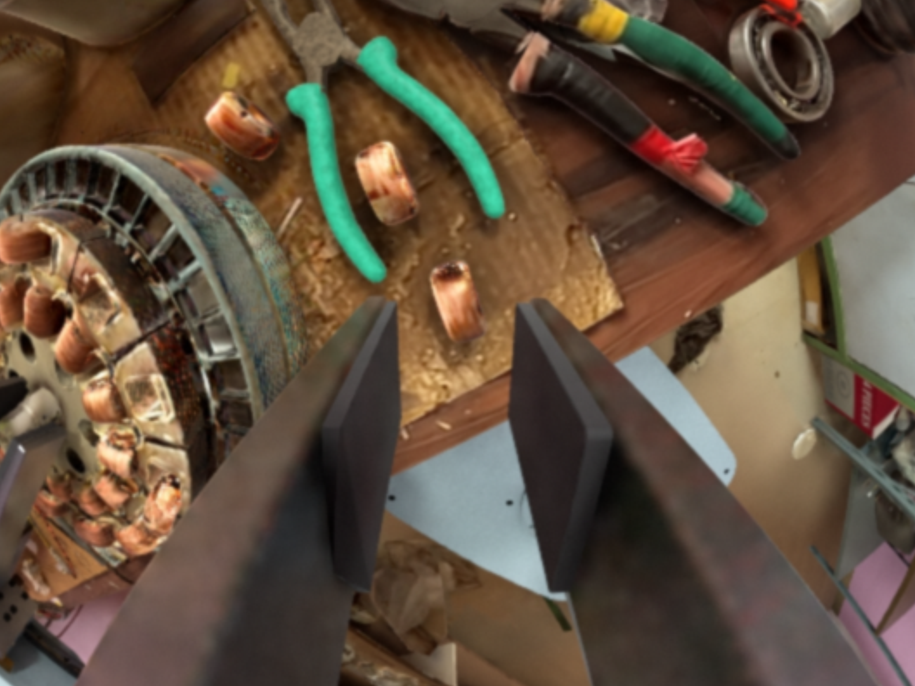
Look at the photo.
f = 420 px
Q: Ignoring left-right and up-down, how far ahead of the fingers along the tool axis is the steel ball bearing @ 811,106 in inches?
A: 2.5
Q: Is the teal handled needle nose pliers @ 311,40 on the left or right of the gripper as seen in the photo?
A: left
Q: Need the vertical delta between the gripper's pointing axis and the teal handled needle nose pliers @ 311,40 in end-effector coordinates. Answer in inches. Use signs: + is up.
A: 3.8
Q: Are the gripper fingertips closer than 3.2 inches to the pliers @ 484,2? Return a boolean.
A: False
Q: Would the rotor ring @ 248,222 remain out ahead of the end effector after it moves 5.1 inches forward? Return a boolean.
A: False
Q: How much further along its pointing direction must the tool tip go to reach the level of the teal handled needle nose pliers @ 311,40 in inches?
A: 2.4
